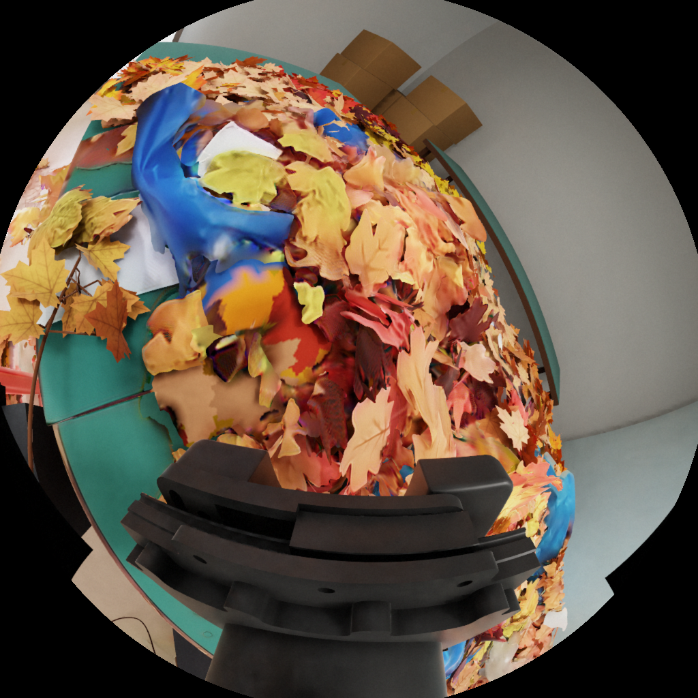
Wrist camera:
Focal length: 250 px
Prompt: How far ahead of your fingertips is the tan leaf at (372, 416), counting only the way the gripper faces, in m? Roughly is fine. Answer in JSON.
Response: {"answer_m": 0.07}

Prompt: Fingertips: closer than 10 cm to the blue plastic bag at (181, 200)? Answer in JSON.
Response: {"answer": false}

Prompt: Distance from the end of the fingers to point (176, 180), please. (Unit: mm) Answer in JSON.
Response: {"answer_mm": 286}

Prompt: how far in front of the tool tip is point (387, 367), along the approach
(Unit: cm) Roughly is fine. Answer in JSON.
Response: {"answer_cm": 10}

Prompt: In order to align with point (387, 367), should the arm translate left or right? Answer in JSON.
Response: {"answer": "right"}

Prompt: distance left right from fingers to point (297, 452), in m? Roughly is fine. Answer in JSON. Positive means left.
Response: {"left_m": 0.04}

